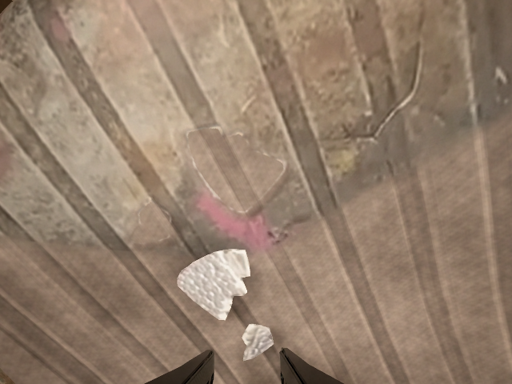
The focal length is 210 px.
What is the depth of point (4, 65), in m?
0.102
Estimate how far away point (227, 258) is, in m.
0.119
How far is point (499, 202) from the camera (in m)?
0.119
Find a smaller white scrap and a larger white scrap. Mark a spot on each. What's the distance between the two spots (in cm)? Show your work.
Smaller white scrap: at (254, 335), depth ≈ 13.1 cm
Larger white scrap: at (218, 292), depth ≈ 12.7 cm
Offset across the image ≈ 3.7 cm
Depth offset = 13.1 - 12.7 = 0.4 cm
Distance = sqrt(offset across the image^2 + depth offset^2) = sqrt(3.7^2 + 0.4^2) = 3.7 cm
